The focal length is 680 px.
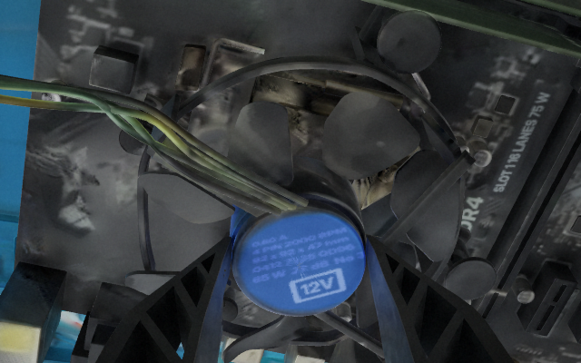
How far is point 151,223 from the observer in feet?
0.75

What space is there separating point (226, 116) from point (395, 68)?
63 millimetres

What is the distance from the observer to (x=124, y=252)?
0.769 ft

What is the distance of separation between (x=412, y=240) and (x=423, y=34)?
5.3 cm

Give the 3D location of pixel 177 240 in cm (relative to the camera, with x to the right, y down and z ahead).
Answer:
(-3.8, 2.0, 23.2)

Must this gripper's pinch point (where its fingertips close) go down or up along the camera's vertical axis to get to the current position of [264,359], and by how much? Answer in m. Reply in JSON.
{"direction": "down", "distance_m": 0.072}

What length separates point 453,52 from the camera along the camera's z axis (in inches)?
7.93

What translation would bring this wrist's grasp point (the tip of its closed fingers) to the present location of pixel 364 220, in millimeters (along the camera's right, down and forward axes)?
(23, -2, 60)

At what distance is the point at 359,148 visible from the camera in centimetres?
16.7

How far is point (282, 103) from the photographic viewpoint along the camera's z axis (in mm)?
203

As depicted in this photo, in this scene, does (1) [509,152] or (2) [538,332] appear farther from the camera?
(2) [538,332]

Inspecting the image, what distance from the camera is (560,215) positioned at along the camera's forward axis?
23.0 cm

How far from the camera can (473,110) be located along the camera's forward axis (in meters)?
0.21

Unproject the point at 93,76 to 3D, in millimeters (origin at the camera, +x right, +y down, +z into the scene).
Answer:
(-56, -30, 195)

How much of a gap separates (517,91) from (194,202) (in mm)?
106

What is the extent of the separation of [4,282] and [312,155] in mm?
174

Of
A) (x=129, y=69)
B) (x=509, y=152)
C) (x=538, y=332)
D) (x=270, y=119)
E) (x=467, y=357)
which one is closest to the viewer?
(x=467, y=357)

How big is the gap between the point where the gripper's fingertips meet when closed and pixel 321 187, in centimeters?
1.5

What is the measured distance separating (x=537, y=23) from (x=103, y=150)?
13.5 centimetres

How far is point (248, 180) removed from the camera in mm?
158

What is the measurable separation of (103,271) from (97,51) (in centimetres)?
8.2

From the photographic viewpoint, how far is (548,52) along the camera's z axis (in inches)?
7.94

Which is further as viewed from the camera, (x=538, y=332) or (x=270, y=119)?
(x=538, y=332)

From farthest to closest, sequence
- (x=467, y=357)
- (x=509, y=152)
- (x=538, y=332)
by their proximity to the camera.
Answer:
1. (x=538, y=332)
2. (x=509, y=152)
3. (x=467, y=357)

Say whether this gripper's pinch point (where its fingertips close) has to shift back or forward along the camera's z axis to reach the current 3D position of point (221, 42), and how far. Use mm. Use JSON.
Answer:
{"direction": "forward", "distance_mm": 25}

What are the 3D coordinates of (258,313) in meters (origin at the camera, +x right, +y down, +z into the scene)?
(-0.012, 0.048, 0.249)

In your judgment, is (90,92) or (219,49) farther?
(219,49)
